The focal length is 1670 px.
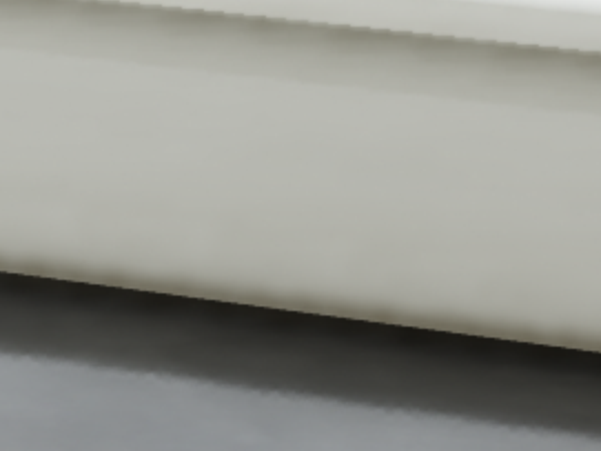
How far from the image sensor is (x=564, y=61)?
28.8cm

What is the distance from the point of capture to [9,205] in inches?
13.04

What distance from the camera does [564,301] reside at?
30.7 cm

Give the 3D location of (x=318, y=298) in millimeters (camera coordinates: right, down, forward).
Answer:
(3, 14, 322)

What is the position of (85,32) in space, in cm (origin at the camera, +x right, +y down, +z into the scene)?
(-3.9, -3.5, 31.1)

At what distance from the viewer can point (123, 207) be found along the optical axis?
32.4cm

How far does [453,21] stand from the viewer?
0.281 m

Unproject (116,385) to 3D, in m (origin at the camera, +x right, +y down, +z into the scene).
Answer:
(-0.033, 0.028, 0.301)

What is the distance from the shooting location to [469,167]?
301 mm

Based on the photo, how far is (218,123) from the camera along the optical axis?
1.021ft

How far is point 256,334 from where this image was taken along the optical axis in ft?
1.065

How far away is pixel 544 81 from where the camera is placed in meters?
0.290
